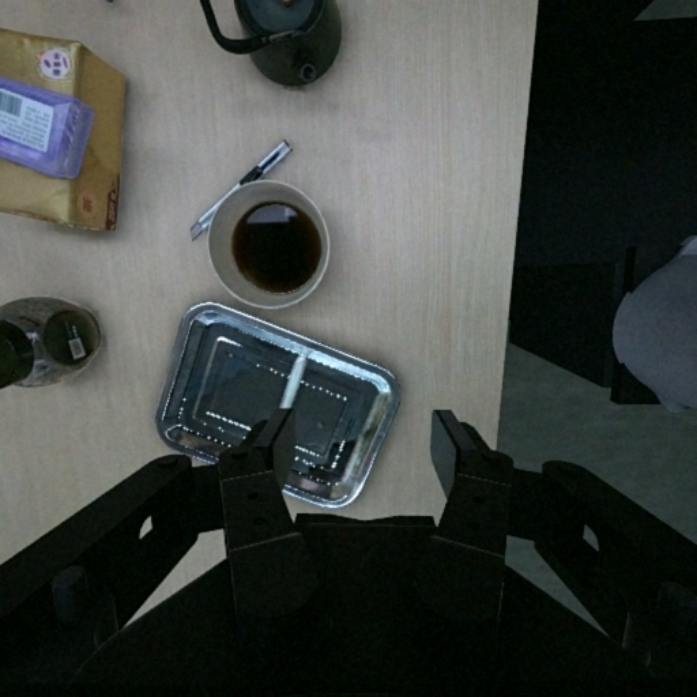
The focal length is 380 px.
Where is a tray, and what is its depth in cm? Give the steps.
Pixel: (222, 396)
Endpoints: (168, 364), (380, 447)
Apparent size = √((380 − 168)² + (447 − 364)²) = 228 px
True size ≈ 26.4 cm
Depth = focal length × true size ÷ apparent size = 380 × 26.4 ÷ 228 = 44.0 cm
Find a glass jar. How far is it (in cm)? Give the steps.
Pixel: (76, 330)
Endpoints: (44, 295), (62, 381)
Apparent size = √((62 − 44)² + (381 − 295)²) = 88 px
True size ≈ 9.4 cm
Depth = focal length × true size ÷ apparent size = 380 × 9.4 ÷ 88 = 40.6 cm
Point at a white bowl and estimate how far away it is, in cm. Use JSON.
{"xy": [257, 267], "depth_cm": 40.2}
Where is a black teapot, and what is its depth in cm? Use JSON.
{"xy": [302, 52], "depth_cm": 34.0}
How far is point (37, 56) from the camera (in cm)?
33.2
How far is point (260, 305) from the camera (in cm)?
37.3
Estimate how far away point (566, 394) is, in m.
1.15
